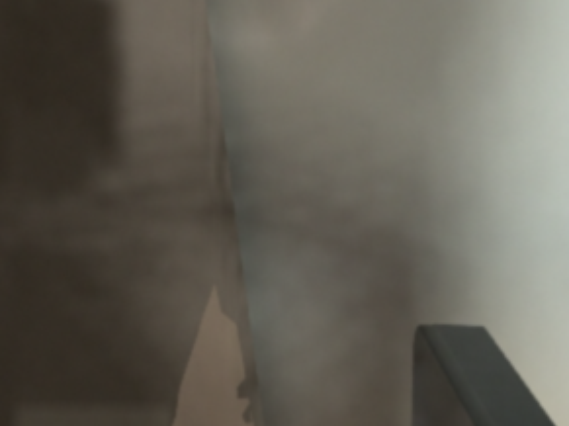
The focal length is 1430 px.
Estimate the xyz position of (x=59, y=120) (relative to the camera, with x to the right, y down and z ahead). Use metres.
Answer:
(-0.038, -0.016, 0.243)

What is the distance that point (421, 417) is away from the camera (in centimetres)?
14.3

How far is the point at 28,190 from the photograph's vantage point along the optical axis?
0.245 meters

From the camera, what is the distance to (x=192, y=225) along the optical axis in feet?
0.825

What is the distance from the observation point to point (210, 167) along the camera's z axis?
25.1 cm

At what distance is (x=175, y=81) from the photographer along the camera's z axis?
0.245 m

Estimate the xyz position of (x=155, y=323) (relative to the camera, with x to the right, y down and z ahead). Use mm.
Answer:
(-23, 20, 255)

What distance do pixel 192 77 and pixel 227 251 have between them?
3.2 cm

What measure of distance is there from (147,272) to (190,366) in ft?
0.064

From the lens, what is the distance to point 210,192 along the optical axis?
251 mm

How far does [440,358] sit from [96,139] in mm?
122

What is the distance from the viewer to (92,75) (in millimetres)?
242

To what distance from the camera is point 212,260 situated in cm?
25.4

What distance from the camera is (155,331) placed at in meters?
0.255

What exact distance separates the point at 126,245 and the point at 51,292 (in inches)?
0.61

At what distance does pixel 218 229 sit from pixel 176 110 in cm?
2.3

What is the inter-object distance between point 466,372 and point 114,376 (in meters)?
0.133

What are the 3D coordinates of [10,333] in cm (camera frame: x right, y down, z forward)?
(-4.8, 2.1, 25.0)
